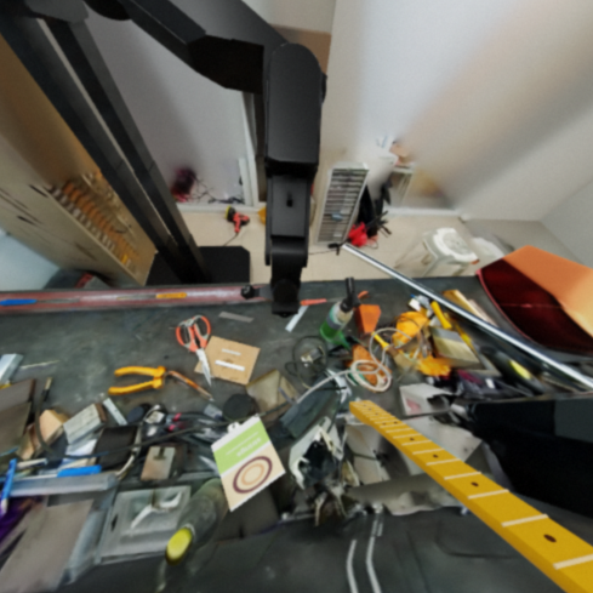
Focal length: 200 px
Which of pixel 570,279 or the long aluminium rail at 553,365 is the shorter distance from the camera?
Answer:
Going with the long aluminium rail at 553,365.
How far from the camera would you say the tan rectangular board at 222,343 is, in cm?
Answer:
Roughly 57.7 cm.
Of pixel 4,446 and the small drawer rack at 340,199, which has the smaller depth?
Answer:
Pixel 4,446, it seems.
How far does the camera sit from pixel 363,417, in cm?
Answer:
The depth is 43.5 cm.
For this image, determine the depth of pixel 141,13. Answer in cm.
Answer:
Around 30.5 cm.
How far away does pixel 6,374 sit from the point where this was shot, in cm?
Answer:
Around 49.6 cm.
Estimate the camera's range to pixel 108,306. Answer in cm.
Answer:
Roughly 59.0 cm from the viewpoint.
